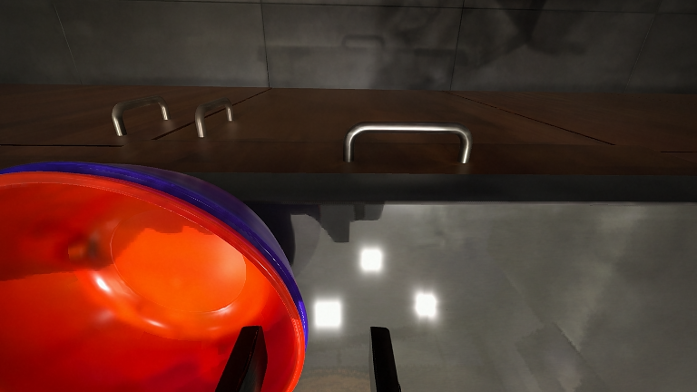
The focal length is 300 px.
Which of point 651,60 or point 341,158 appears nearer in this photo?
point 341,158

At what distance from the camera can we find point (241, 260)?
0.155 m

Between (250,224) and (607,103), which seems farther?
(607,103)

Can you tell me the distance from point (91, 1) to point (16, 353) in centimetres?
114.9

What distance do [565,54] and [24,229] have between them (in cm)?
127.7

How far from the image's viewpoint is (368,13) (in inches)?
35.33

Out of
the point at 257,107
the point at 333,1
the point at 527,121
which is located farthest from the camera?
the point at 333,1

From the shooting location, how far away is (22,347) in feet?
0.435

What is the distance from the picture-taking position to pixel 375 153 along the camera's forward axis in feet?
0.865

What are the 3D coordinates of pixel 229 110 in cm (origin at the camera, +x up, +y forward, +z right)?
(12.1, 41.6, -16.8)

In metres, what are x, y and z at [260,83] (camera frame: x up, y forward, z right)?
(0.369, 0.975, -0.291)

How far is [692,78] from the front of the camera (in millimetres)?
1002

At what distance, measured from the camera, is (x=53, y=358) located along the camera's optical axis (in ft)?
0.459

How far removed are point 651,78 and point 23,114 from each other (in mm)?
1625

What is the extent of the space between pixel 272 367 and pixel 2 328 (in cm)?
11.6

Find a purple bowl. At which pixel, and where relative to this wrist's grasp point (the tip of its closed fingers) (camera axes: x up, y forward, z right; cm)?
[169,185], offset (5.9, -2.1, -4.5)

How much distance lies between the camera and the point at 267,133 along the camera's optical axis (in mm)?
355

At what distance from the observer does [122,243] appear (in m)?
0.148
